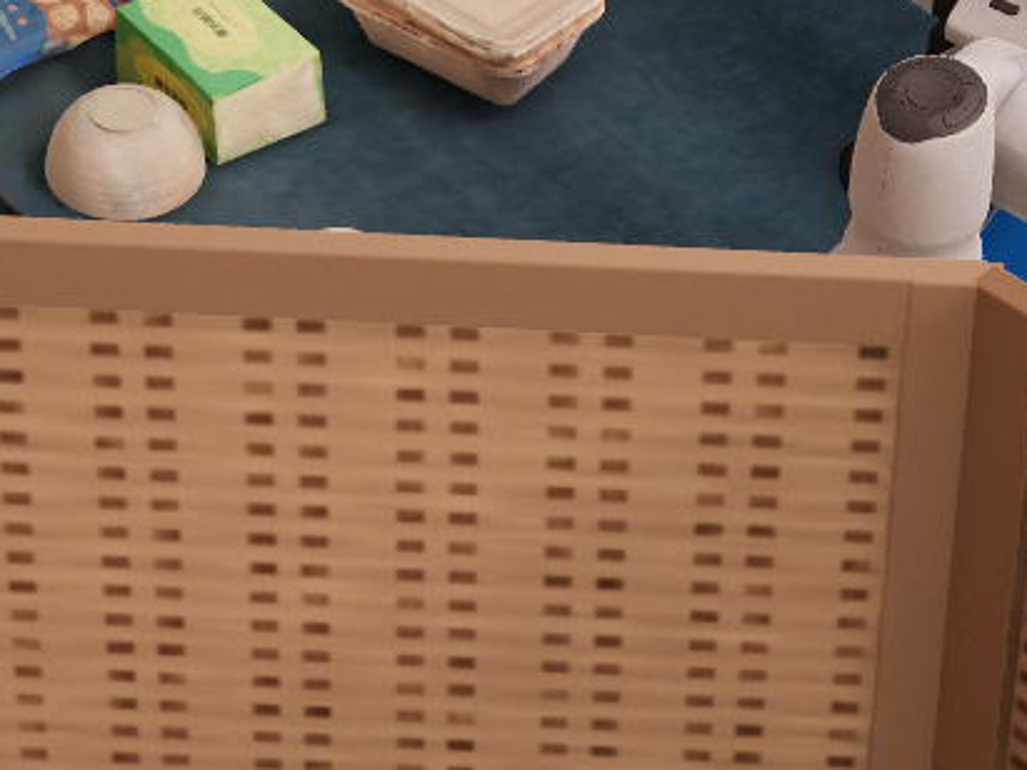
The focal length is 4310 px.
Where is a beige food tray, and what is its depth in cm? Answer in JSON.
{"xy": [378, 26], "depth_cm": 325.8}
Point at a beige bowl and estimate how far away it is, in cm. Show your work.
Pixel: (113, 176)
Opposite edges: (47, 152), (201, 152)
Size in the image = 201 − 47 = 154 px
Physical size ≈ 11.2 cm
Depth = focal length × physical size ÷ size in the image = 4310 × 11.2 ÷ 154 = 313.5 cm
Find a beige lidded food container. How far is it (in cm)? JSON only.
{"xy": [520, 53], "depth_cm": 317.4}
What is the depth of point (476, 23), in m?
3.194
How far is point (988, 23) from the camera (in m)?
2.977
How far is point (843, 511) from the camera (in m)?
1.740
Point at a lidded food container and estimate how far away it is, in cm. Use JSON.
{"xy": [543, 51], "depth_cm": 319.6}
